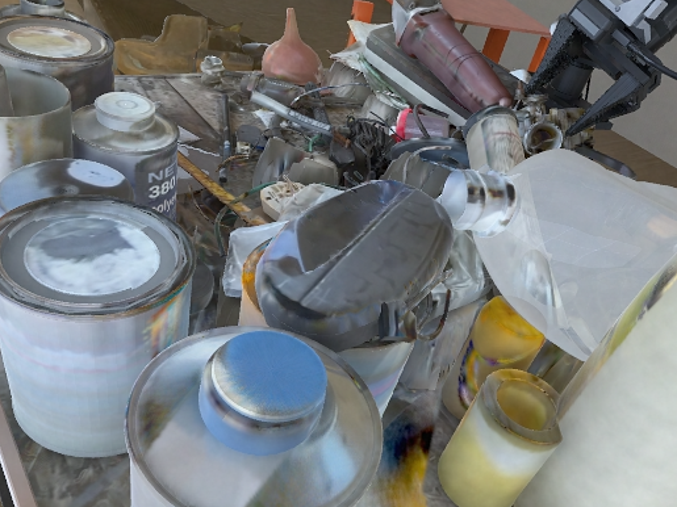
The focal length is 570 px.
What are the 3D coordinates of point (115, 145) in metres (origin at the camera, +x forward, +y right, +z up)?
(0.459, -0.176, 0.085)

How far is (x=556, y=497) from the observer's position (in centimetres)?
32.6

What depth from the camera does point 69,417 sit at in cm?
31.7

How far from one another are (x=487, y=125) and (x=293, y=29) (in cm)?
43.4

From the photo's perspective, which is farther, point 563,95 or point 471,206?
point 563,95

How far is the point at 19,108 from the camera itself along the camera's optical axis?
1.554 feet

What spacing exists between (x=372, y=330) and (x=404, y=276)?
0.035 meters

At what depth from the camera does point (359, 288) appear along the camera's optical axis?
28.7 cm

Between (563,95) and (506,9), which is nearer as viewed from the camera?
(563,95)

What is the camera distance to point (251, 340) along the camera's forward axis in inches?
8.81

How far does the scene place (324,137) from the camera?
2.372 feet

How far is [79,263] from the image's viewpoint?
303mm

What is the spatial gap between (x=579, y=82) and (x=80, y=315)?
1.026m

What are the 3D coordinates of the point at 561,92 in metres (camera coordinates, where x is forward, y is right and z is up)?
(1.068, 0.416, 0.299)

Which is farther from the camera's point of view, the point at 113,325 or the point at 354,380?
the point at 113,325

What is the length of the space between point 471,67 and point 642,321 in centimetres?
54.5

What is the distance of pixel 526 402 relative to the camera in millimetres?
362
